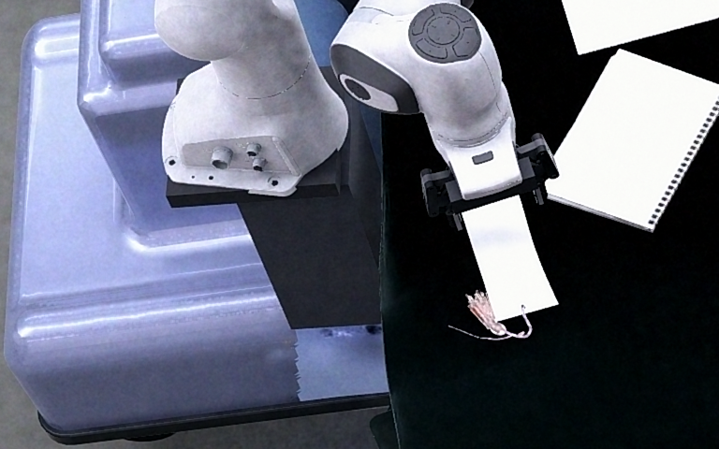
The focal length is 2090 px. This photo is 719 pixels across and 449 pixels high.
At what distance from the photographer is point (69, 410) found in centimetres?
293.0

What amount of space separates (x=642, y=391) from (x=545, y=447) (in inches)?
4.75

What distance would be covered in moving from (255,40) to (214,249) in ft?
2.264

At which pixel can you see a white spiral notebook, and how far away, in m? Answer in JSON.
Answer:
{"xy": [644, 137], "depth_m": 2.387}

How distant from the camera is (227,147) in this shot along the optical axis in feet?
7.898

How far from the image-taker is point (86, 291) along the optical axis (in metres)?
2.859

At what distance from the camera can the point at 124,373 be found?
2849mm

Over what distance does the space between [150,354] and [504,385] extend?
2.323ft

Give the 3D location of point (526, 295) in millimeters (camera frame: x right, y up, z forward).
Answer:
(185, -78, 2314)

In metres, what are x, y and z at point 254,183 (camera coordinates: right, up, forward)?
(-0.122, 0.047, 2.432)

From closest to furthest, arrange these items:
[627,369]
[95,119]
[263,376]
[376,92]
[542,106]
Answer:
[376,92] < [627,369] < [542,106] < [95,119] < [263,376]

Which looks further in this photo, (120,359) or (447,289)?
(120,359)

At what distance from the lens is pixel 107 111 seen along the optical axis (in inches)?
104.23

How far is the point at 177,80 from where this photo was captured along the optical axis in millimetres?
2539

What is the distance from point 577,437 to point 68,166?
1.050m

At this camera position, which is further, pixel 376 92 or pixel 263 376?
pixel 263 376

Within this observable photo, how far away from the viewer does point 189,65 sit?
102.46 inches

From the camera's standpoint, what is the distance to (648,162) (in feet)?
7.770

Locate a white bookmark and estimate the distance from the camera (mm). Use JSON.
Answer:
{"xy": [498, 224], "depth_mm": 2370}
